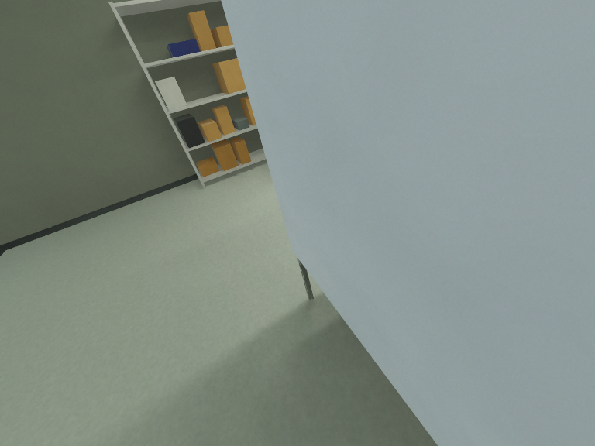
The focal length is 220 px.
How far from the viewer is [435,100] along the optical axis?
0.711 ft

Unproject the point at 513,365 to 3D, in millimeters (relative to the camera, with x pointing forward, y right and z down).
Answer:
(266, 259, 172)

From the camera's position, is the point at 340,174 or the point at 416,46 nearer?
the point at 416,46

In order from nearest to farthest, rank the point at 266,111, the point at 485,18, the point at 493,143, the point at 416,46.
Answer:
the point at 485,18, the point at 493,143, the point at 416,46, the point at 266,111

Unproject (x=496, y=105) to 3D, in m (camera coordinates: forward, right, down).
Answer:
(0.176, 0.159, -0.093)

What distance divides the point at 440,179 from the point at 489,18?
134 millimetres

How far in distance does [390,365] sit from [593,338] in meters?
0.536

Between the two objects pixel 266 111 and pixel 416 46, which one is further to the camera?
pixel 266 111

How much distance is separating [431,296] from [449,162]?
8.62 inches

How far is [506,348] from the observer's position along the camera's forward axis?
26.4cm

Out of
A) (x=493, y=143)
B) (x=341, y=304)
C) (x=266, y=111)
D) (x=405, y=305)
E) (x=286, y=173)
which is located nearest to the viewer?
(x=493, y=143)

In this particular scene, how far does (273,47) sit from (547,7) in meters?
0.439

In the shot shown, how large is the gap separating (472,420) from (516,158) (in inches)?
18.31

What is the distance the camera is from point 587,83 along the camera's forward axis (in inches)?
5.27

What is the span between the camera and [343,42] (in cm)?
28.7

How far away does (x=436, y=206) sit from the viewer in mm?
267

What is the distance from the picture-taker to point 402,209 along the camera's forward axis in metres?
0.321

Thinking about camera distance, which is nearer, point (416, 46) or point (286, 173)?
point (416, 46)

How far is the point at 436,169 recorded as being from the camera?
9.69 inches

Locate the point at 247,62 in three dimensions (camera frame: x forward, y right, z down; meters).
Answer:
(0.617, -0.139, -0.448)

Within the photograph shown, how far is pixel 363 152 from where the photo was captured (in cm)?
34.3

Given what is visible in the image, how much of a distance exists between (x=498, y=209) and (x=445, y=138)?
0.083 meters

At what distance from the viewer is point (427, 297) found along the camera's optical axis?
1.167ft
